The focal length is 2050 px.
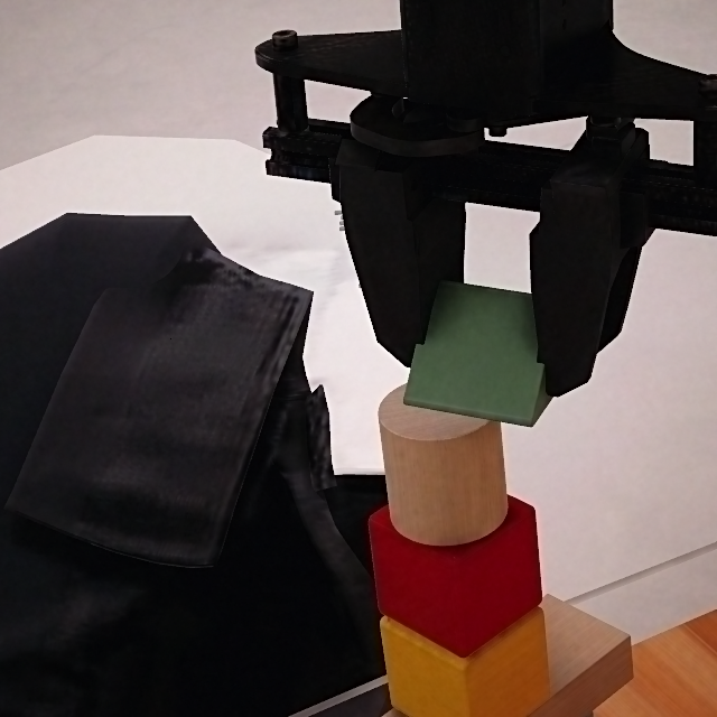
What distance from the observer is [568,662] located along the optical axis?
1.735ft

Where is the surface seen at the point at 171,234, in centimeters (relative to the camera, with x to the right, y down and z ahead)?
(-9.1, -6.0, 99.5)

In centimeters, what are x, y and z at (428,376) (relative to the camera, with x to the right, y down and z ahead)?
(1.5, 0.4, 42.9)

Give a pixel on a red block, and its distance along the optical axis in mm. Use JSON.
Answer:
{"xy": [441, 602], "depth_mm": 483}

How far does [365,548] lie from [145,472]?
3.93 inches

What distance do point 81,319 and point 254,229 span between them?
146mm

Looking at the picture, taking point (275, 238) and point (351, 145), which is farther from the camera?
point (275, 238)

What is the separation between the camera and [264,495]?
0.780 m

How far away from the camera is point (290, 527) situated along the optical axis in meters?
0.774

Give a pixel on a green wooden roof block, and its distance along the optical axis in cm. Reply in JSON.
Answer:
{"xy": [463, 378], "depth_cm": 42.6}

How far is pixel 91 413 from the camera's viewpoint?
815mm

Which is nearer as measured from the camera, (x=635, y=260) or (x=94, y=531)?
(x=635, y=260)

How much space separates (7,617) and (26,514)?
0.137 feet

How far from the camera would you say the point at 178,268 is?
95.4 centimetres

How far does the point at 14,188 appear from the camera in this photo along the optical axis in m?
1.101

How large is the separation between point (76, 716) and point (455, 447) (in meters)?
0.300

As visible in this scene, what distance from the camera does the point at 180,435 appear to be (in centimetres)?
79.5

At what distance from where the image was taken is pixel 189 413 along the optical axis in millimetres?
807

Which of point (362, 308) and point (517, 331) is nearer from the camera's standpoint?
point (517, 331)
